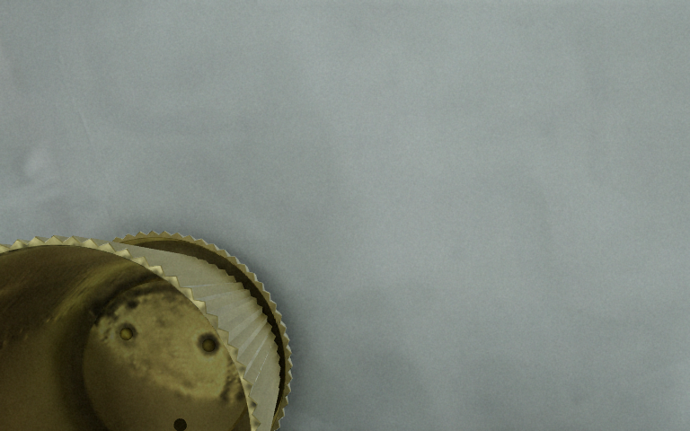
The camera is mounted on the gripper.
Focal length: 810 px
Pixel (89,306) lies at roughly 28.3 cm from the camera.
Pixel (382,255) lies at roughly 28.2 cm from the camera.
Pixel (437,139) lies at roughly 28.0 cm from the camera.
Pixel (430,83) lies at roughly 28.0 cm from the camera.
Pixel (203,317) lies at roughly 27.7 cm from the camera.
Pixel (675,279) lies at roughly 27.5 cm from the camera.
